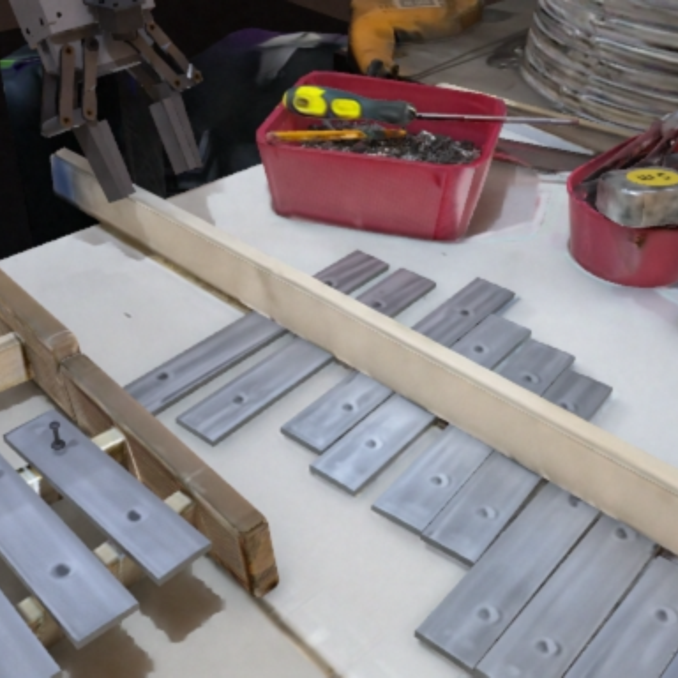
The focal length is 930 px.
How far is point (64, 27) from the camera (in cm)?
63.6
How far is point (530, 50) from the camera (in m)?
1.01
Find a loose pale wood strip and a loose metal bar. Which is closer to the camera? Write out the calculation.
Loose pale wood strip: at (352, 334), depth ≈ 60.1 cm
Loose metal bar: at (597, 567), depth ≈ 48.2 cm
Comparison: 48.2 < 60.1
Closer to the camera: loose metal bar
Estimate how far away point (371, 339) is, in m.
0.59
